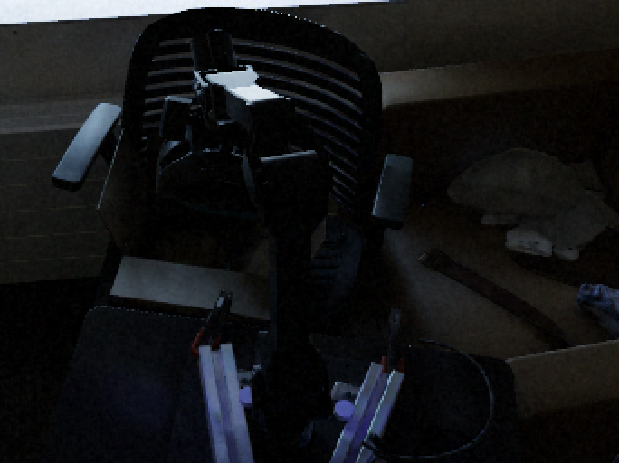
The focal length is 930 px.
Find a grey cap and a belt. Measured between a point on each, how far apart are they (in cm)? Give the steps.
Grey cap: at (522, 170), depth ~ 177.3 cm
Belt: at (533, 317), depth ~ 165.2 cm
Offset in the image plane ~ 26.4 cm
Depth offset = 177.3 - 165.2 = 12.1 cm
Straight-line distance = sqrt(offset in the image plane**2 + depth offset**2) = sqrt(26.4**2 + 12.1**2) = 29.0 cm
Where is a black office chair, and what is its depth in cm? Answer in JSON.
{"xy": [91, 141], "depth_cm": 160.8}
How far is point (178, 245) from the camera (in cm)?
177.4
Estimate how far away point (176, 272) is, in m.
1.554
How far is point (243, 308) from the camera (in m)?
1.494
